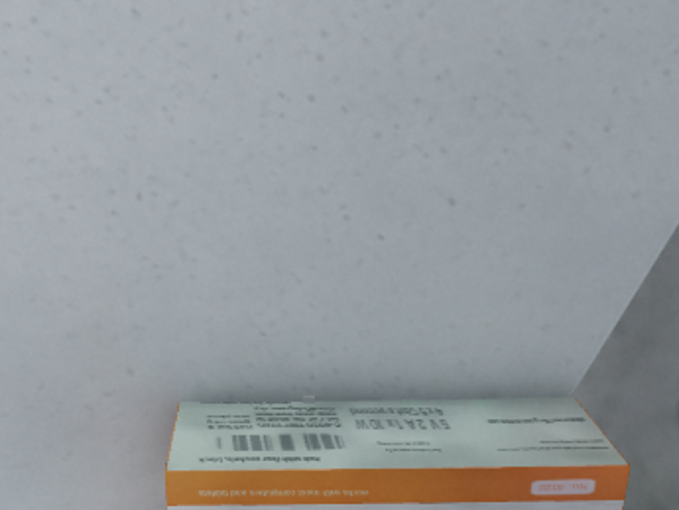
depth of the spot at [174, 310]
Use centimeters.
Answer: 24.7 centimeters
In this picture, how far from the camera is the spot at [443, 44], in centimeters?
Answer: 23.4 centimeters
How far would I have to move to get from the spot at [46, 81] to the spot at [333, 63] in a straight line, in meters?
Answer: 0.078 meters
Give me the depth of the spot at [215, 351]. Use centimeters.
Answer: 25.2 centimeters
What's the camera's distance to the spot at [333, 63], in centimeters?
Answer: 23.3 centimeters
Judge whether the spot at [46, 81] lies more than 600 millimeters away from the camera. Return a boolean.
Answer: false
